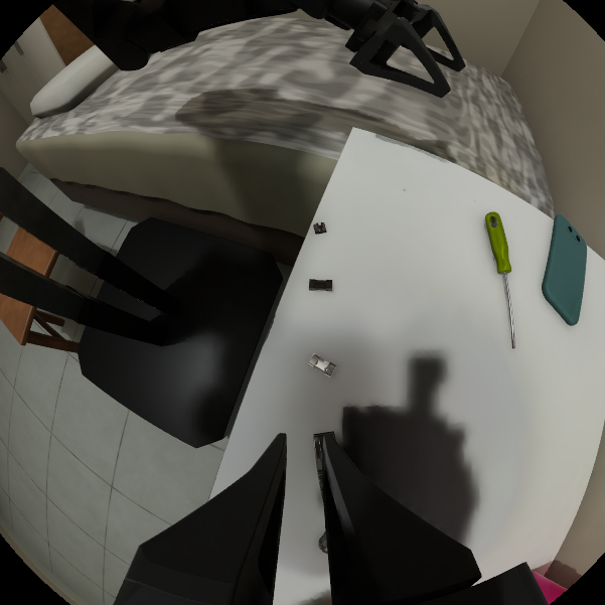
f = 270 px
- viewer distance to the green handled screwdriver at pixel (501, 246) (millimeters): 214
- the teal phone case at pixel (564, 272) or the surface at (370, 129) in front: teal phone case at pixel (564, 272)
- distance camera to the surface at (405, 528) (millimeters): 37
